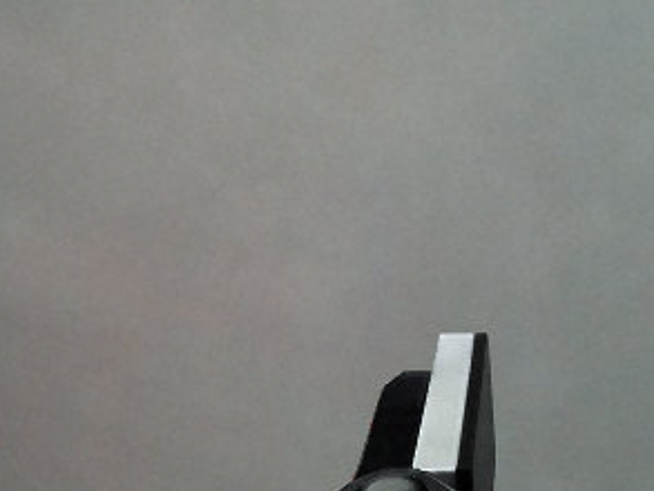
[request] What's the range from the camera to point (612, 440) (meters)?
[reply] 0.393
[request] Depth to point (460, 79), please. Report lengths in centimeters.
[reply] 41.5
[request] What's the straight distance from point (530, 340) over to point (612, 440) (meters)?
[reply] 0.048
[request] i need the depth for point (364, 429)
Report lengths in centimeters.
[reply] 47.7
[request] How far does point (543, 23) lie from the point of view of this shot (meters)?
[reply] 0.386
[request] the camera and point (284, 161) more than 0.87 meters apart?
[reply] No
